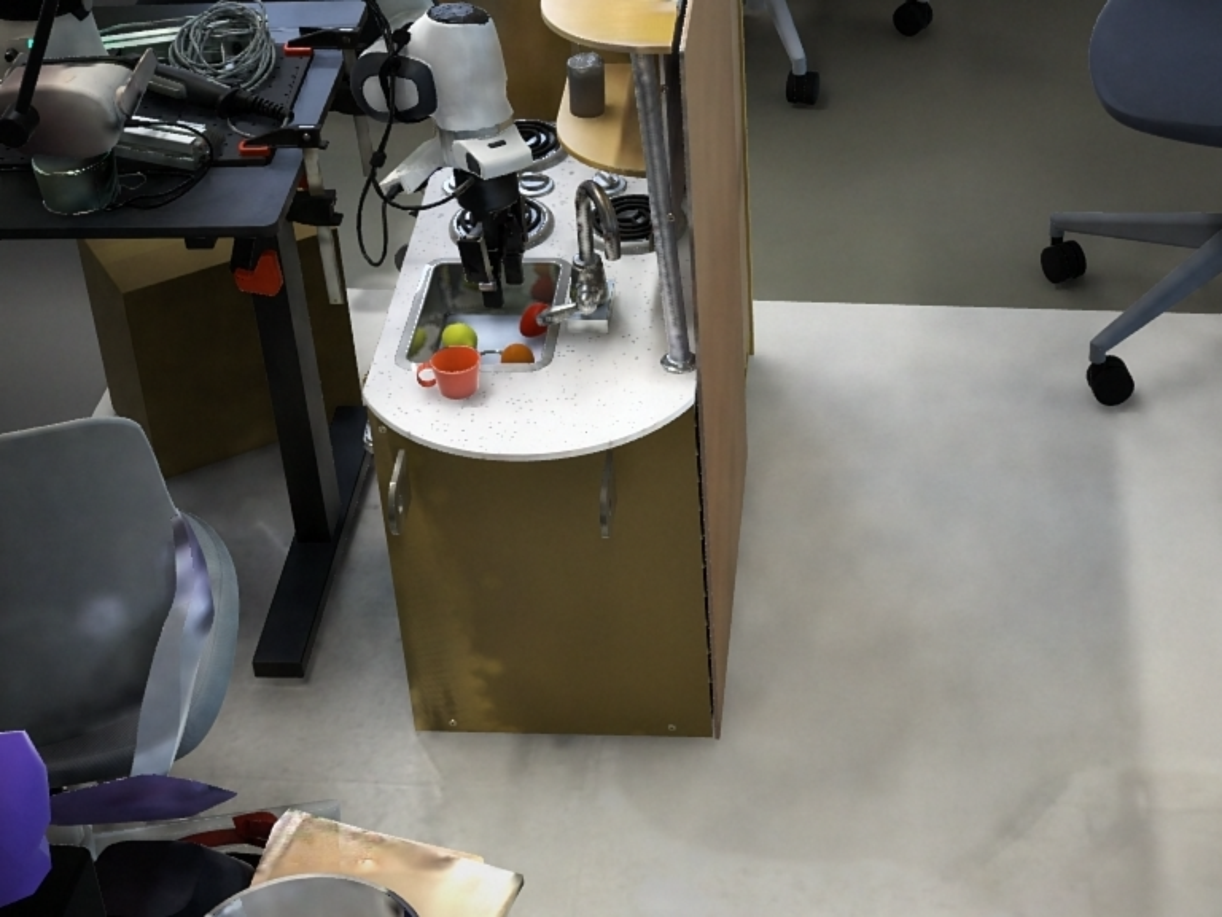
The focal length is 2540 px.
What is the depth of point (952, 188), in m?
4.349
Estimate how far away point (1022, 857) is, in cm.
305.2
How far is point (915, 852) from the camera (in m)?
3.069
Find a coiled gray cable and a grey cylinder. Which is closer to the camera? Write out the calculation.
Coiled gray cable: at (193, 23), depth: about 328.3 cm
Grey cylinder: at (581, 89), depth: about 290.9 cm
Compare the depths: 290.9 < 328.3
Answer: grey cylinder
